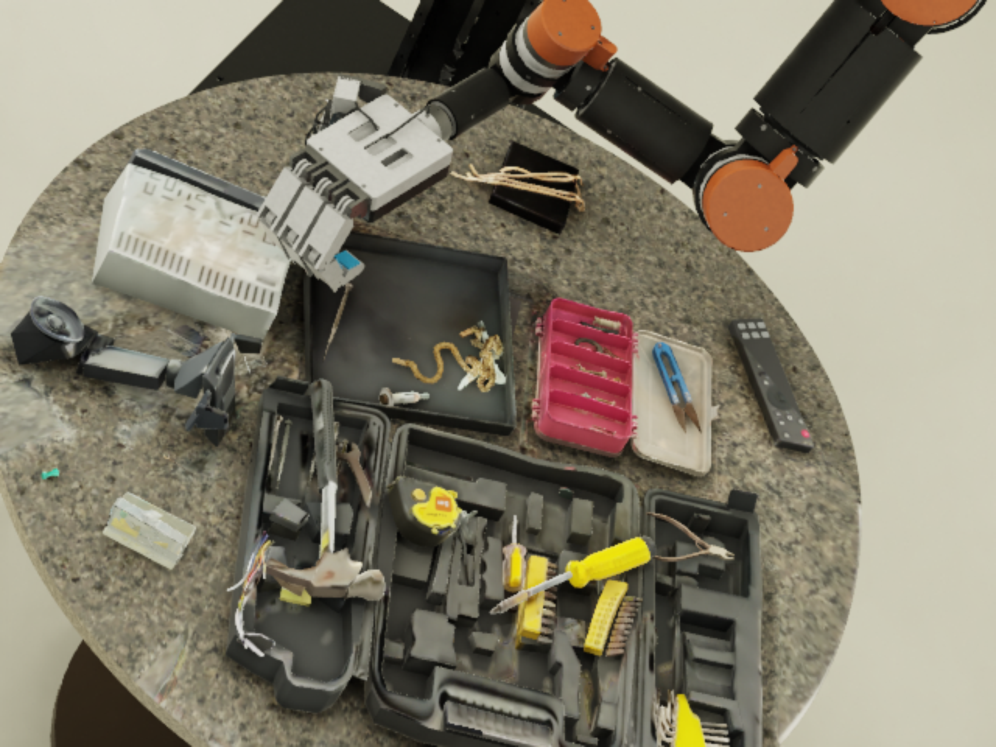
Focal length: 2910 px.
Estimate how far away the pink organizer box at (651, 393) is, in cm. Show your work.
Real size ≈ 21.0 cm
Edges: (538, 365), (717, 410)
Size in pixels = √((717 − 538)² + (410 − 365)²) = 185 px
Depth = focal length × real size / size in pixels = 2910 × 21.0 / 185 = 330.3 cm
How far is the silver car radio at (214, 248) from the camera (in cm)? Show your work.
Real size ≈ 20.4 cm
Edges: (103, 210), (286, 273)
Size in pixels = √((286 − 103)² + (273 − 210)²) = 194 px
Depth = focal length × real size / size in pixels = 2910 × 20.4 / 194 = 306.0 cm
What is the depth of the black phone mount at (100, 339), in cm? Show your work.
Real size ≈ 22.0 cm
Edges: (28, 312), (234, 390)
Size in pixels = √((234 − 28)² + (390 − 312)²) = 220 px
Depth = focal length × real size / size in pixels = 2910 × 22.0 / 220 = 291.0 cm
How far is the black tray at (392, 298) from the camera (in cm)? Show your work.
Real size ≈ 23.5 cm
Edges: (303, 313), (511, 346)
Size in pixels = √((511 − 303)² + (346 − 313)²) = 211 px
Depth = focal length × real size / size in pixels = 2910 × 23.5 / 211 = 324.1 cm
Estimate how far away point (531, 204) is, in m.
3.249
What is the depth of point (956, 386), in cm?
436.9
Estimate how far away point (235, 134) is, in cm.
318.9
